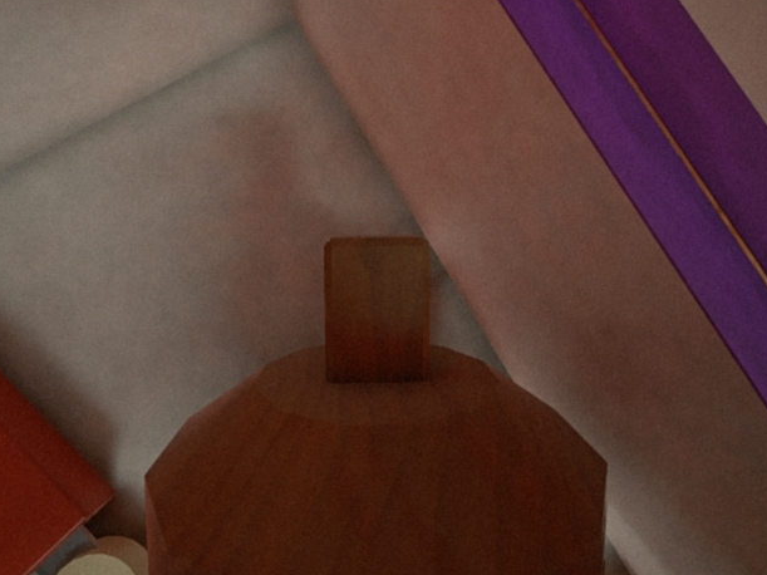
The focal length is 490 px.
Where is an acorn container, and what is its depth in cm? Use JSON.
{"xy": [283, 522], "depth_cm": 5.2}
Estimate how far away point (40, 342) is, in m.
0.119
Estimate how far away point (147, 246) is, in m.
0.123
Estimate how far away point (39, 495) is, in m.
0.101
